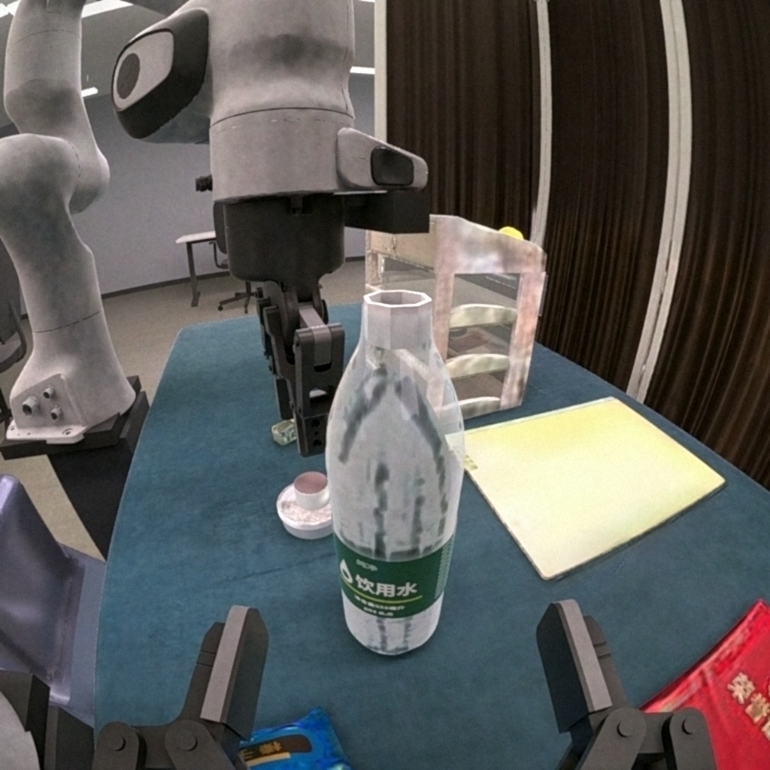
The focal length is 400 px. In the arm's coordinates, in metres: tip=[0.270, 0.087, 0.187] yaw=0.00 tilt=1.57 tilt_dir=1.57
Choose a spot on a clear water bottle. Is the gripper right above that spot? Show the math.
Clear water bottle: at (395, 505)
Going straight down, the gripper lands at: (395, 726)
Gap right in the image ≈ -0.002 m
Gap up in the image ≈ 0.046 m
Image right, in the arm's axes = (cos(yaw), sin(yaw)) = (cos(0.00), sin(0.00)) = (1.000, 0.000)
Image up, in the arm's axes = (-sin(yaw), cos(yaw)) = (0.000, 1.000)
Move = gap right × image right + gap up × image up = -0.002 × (1.000, 0.000) + 0.046 × (0.000, 1.000) = (-0.002, 0.046) m
Goal = tip + move = (0.270, 0.087) + (-0.002, 0.046) = (0.268, 0.133) m
Distance to move = √((-0.002)² + 0.046²) = 0.046 m
Lined up (within 0.02 m)? 0.046 ≥ 0.02, so no
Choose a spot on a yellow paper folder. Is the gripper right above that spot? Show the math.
Yellow paper folder: at (613, 485)
Going straight down, the gripper lands at: (395, 726)
Gap right in the image ≈ 0.231 m
Gap up in the image ≈ 0.205 m
Image right, in the arm's axes = (cos(yaw), sin(yaw)) = (cos(0.00), sin(0.00)) = (1.000, 0.000)
Image up, in the arm's axes = (-sin(yaw), cos(yaw)) = (0.000, 1.000)
Move = gap right × image right + gap up × image up = 0.231 × (1.000, 0.000) + 0.205 × (0.000, 1.000) = (0.231, 0.205) m
Goal = tip + move = (0.270, 0.087) + (0.231, 0.205) = (0.501, 0.292) m
Distance to move = √(0.231² + 0.205²) = 0.309 m
Lined up (within 0.02 m)? 0.309 ≥ 0.02, so no
